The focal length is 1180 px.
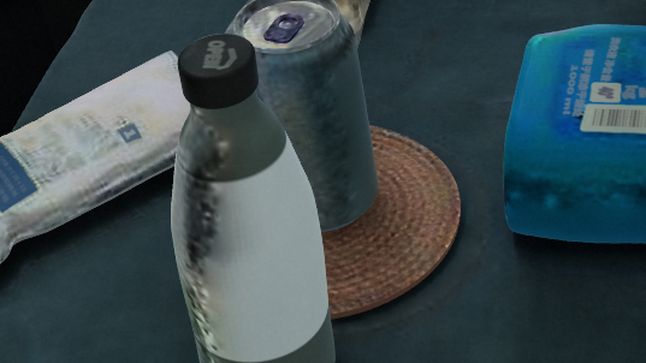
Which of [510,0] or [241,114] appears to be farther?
[510,0]

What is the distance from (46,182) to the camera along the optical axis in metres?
0.680

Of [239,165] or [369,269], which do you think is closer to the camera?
[239,165]

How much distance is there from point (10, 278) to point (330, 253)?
18.4 cm

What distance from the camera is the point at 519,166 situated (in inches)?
23.43

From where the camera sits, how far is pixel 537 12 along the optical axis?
0.798 metres

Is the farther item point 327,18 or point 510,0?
point 510,0

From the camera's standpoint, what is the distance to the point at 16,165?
689 millimetres

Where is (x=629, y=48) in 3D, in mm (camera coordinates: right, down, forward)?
(164, -71, 635)

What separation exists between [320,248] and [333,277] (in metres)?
0.107

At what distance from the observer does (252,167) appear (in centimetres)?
47.1

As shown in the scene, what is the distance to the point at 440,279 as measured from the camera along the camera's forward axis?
625 millimetres

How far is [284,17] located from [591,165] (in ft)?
0.559

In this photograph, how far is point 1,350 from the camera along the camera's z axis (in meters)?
0.626

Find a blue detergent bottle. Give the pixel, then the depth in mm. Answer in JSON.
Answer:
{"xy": [593, 164], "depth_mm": 584}

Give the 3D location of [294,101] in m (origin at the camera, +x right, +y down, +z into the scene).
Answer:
(-0.014, -0.040, 0.589)

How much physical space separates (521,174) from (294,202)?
0.153 m

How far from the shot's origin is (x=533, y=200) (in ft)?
1.967
